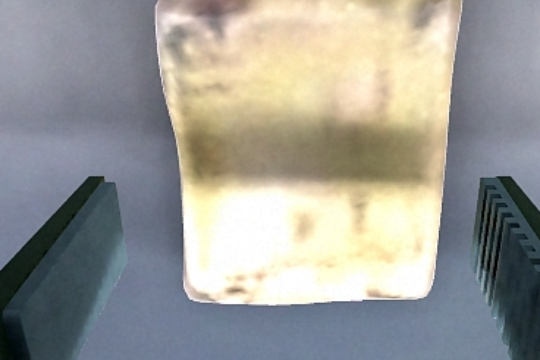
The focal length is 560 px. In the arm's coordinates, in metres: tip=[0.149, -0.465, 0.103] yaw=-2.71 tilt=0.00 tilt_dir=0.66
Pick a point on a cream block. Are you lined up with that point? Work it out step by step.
Cream block: at (332, 185)
Spot straight below the gripper: (302, 187)
Offset right in the picture ≈ 0.009 m
Offset up in the picture ≈ 0.000 m
Picture right, in the arm's axes = (cos(yaw), sin(yaw)) = (cos(-2.71), sin(-2.71)) = (-0.908, -0.418)
Picture up, in the arm's axes = (-sin(yaw), cos(yaw)) = (0.418, -0.908)
Move = offset right * picture right + offset up * picture up = 0.009 * (-0.908, -0.418) + 0.000 * (0.418, -0.908) = (-0.008, -0.004) m
Target = tip + move = (0.149, -0.465) + (-0.008, -0.004) = (0.141, -0.469) m
Length of the move = sqrt((-0.008)^2 + (-0.004)^2) = 0.009 m
Lined up (within 0.02 m)? 0.009 < 0.02, so yes
